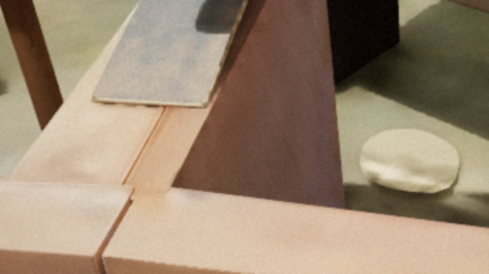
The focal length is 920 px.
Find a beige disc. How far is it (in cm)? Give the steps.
Position in the image: (436, 168)
Endpoints: (362, 151), (457, 168)
Apparent size = sqrt((457 - 362)^2 + (168 - 151)^2) = 97 px
Real size ≈ 10.7 cm
Distance = focal length * real size / apparent size = 920 * 10.7 / 97 = 101.5 cm
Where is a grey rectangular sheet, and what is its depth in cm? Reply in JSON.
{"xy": [168, 16], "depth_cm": 53.5}
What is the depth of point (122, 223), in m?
0.405
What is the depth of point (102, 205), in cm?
41.5
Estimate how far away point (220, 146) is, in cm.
49.4
